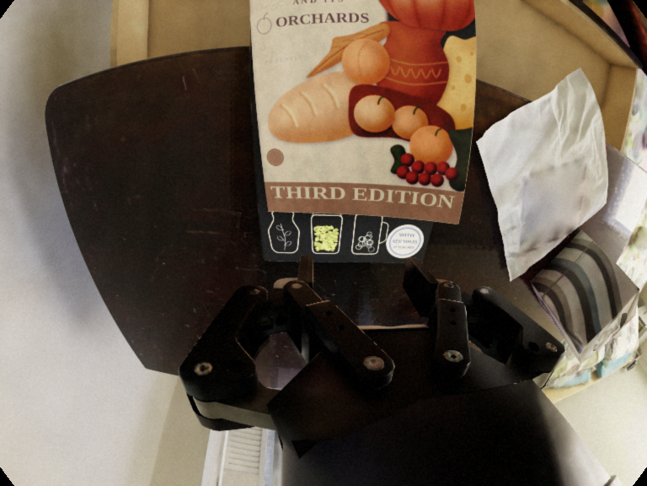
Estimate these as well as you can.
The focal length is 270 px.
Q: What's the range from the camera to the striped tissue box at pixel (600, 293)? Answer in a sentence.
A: The depth of the striped tissue box at pixel (600, 293) is 205 millimeters.
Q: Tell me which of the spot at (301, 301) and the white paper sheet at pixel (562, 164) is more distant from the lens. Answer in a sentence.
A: In terms of distance to the camera, between the spot at (301, 301) and the white paper sheet at pixel (562, 164) the larger belongs to the white paper sheet at pixel (562, 164).
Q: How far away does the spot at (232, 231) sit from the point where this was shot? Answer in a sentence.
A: Relative to the camera, the spot at (232, 231) sits at a depth of 251 millimeters.
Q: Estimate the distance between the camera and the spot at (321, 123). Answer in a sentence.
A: The spot at (321, 123) lies at roughly 149 millimeters from the camera.
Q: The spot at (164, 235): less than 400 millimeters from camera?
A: yes
